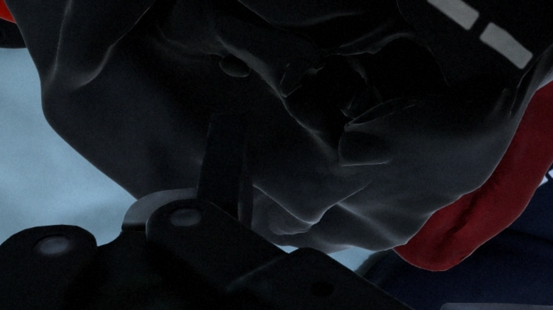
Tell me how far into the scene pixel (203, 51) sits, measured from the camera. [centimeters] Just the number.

23.0

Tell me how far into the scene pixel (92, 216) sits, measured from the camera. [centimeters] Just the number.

38.7

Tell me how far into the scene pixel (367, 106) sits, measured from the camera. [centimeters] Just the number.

19.6

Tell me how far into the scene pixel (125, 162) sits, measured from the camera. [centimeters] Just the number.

25.9

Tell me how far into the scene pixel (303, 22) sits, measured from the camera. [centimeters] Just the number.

19.5

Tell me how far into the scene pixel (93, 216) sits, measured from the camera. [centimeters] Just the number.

38.7

